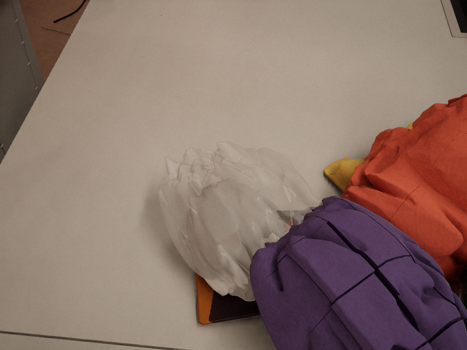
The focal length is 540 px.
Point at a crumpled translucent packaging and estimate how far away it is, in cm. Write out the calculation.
Location: (252, 200)
Endpoints: (186, 262), (267, 148)
Size in the image = sqrt((267 - 186)^2 + (262 - 148)^2) = 140 px
Physical size: about 12.7 cm
Depth = focal length * physical size / size in the image = 540 * 12.7 / 140 = 49.0 cm
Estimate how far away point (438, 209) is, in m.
0.447
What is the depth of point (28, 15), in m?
2.195
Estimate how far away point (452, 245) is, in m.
0.439
